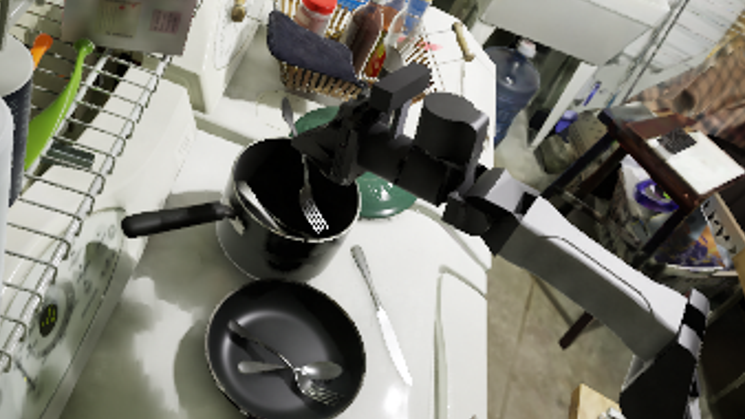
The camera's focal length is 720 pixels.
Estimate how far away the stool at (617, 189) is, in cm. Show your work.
Actual size ~ 35.3 cm
Edges: (582, 155), (668, 238)
Size in the image = sqrt((668 - 582)**2 + (238 - 155)**2) = 120 px
Depth = focal length * actual size / size in the image = 720 * 35.3 / 120 = 211.8 cm
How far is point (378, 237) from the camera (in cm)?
113.9
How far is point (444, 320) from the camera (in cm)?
109.3
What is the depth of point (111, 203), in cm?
86.7
